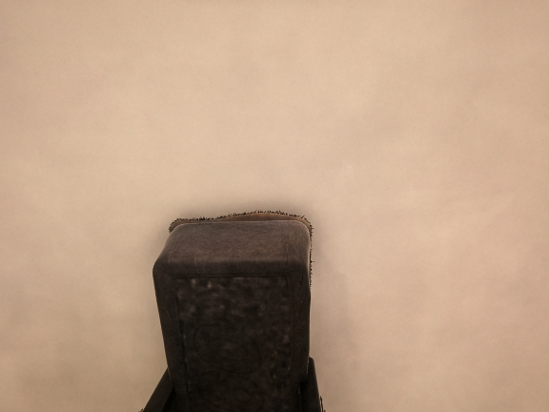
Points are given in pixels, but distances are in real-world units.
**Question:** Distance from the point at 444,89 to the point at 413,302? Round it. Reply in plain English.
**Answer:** The point at 413,302 and the point at 444,89 sit about 9 cm from each other.

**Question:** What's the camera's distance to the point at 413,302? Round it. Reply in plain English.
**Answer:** By my estimate, the point at 413,302 is 13 cm from the camera.

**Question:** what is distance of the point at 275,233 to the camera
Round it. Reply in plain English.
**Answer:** Looking through the camera, the point at 275,233 is about 10 cm away.

